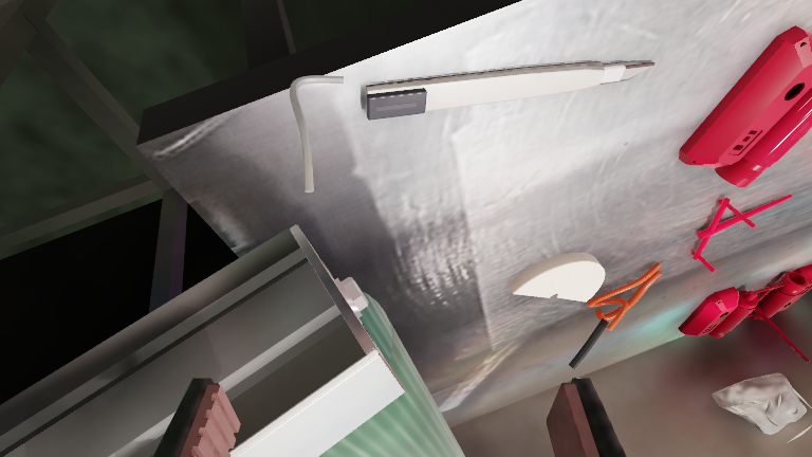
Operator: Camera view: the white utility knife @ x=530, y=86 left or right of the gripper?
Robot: right
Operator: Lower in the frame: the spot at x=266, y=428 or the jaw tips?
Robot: the spot at x=266, y=428
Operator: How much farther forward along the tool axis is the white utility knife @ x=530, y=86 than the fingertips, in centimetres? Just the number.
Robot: 14.0
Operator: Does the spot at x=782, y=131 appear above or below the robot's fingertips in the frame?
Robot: above
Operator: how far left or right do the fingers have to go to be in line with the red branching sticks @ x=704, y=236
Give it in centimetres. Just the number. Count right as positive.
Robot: 27.3
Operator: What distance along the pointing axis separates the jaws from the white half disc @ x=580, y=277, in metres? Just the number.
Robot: 0.190
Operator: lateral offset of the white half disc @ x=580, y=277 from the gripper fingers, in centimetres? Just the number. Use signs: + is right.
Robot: 15.5
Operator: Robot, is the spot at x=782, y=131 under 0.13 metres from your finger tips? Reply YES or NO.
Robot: NO
